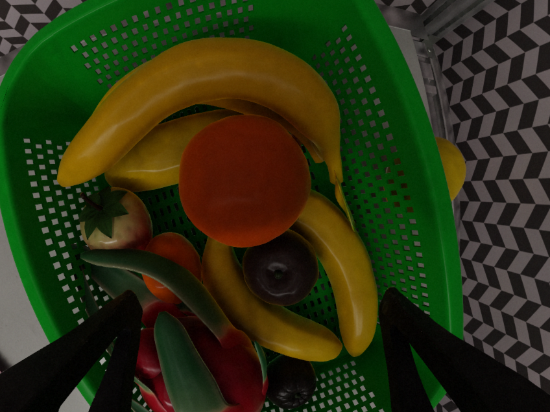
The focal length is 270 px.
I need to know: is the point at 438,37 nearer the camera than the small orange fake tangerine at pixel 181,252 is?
No
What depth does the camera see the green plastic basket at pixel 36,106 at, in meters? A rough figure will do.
0.13 m
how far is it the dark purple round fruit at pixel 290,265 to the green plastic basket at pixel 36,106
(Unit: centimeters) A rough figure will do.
21 cm
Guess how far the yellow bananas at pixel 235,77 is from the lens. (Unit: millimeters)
118 mm
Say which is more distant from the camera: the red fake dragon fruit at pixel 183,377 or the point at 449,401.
The point at 449,401
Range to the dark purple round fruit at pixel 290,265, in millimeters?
164 mm
